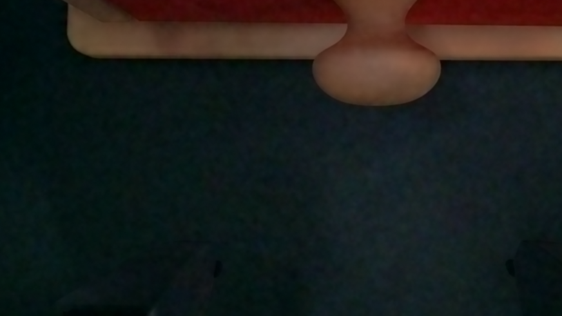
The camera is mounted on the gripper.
1. How much does the wrist need to advance for the fingertips to be even with the spot at <445, 16>? Use a full sentence.
The spot at <445, 16> lies ahead of the gripper tips, along the gripper axis, by 59 millimeters.
2. How far left or right should I steer the arm to line up with the spot at <445, 16>? Use a full sentence.
With respect to the gripper tips, the lateral displacement of the spot at <445, 16> is 22 millimeters right.
